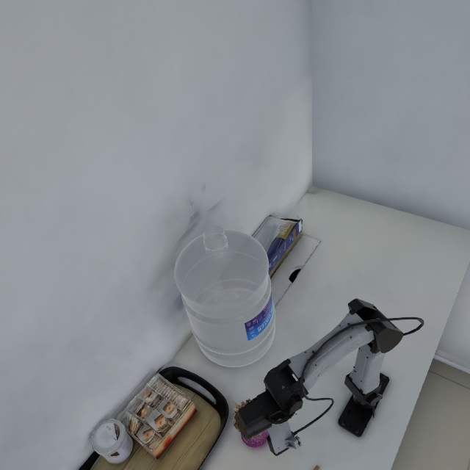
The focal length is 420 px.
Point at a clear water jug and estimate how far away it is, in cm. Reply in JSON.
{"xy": [215, 268], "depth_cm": 108.5}
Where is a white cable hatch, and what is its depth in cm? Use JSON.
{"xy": [306, 243], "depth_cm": 166.8}
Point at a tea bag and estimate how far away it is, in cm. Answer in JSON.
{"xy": [145, 437], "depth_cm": 113.4}
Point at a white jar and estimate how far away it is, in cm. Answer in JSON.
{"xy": [120, 457], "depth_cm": 113.9}
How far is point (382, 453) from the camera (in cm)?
109.5
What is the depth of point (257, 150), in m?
1.40
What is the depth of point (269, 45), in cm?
126.0
